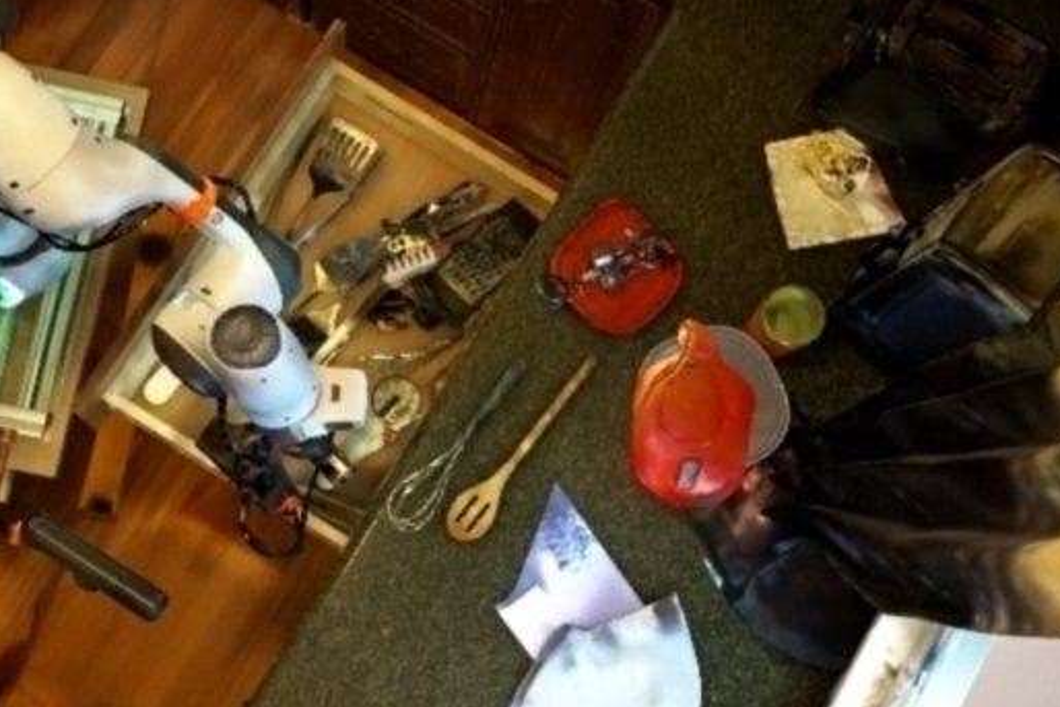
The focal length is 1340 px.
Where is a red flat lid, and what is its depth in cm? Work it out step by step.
Location: (594, 299)
Opposite edges: (579, 313), (676, 290)
Span in pixels = sqrt((676 - 579)**2 + (313 - 290)**2) = 100 px
Physical span ~ 13.6 cm
Distance from the camera = focal length * physical span / span in pixels = 1340 * 13.6 / 100 = 182.2 cm
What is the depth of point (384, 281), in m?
1.916
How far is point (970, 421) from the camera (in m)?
1.490
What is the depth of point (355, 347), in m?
1.936
